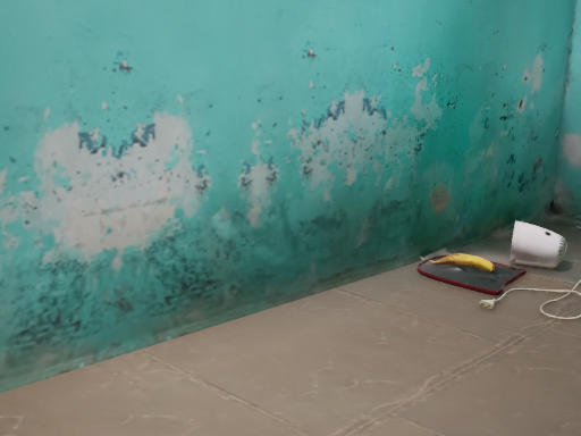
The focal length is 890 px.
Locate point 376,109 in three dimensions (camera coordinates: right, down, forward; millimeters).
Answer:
(211, -267, 2186)

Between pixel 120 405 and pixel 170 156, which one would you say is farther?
pixel 170 156

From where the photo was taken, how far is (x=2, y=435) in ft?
4.898

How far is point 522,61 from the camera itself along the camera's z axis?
2.596 m

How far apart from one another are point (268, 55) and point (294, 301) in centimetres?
59.1

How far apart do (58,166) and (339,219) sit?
0.784 m

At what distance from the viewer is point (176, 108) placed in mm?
1779

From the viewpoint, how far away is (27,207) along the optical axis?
160.4 centimetres

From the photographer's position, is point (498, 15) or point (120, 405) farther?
point (498, 15)

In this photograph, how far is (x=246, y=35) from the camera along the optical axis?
1.862 metres

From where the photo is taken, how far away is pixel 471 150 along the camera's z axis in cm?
250.6

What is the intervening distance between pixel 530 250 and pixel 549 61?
0.676m

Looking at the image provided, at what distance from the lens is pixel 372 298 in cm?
215.0

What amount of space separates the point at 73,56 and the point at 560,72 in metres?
1.697

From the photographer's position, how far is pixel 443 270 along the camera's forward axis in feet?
7.650

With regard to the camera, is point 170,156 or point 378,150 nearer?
point 170,156

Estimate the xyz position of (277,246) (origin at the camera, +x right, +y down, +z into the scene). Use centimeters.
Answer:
(-3.0, 6.7, 205.4)
